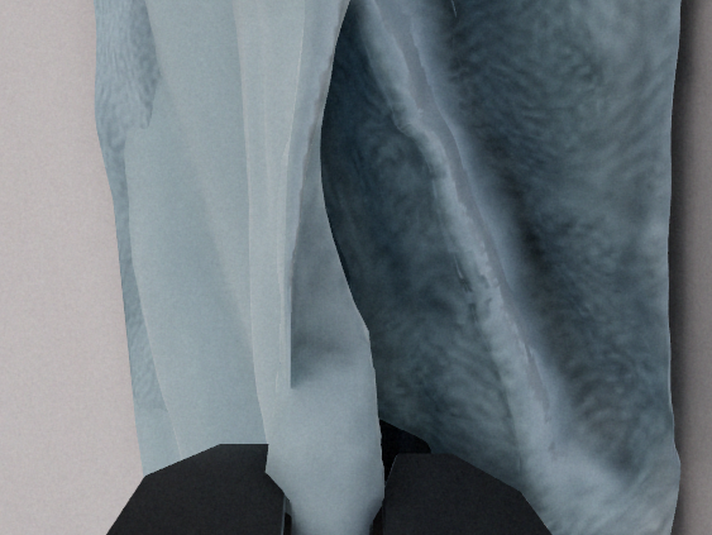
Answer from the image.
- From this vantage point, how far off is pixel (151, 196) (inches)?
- 6.4 in
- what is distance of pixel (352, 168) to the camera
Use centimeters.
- 10.1 cm
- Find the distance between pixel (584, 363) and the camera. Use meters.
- 0.103 m
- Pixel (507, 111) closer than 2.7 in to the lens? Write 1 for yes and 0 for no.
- 0
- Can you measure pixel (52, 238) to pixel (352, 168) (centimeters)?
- 13.3 cm
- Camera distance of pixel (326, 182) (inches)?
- 4.1 in
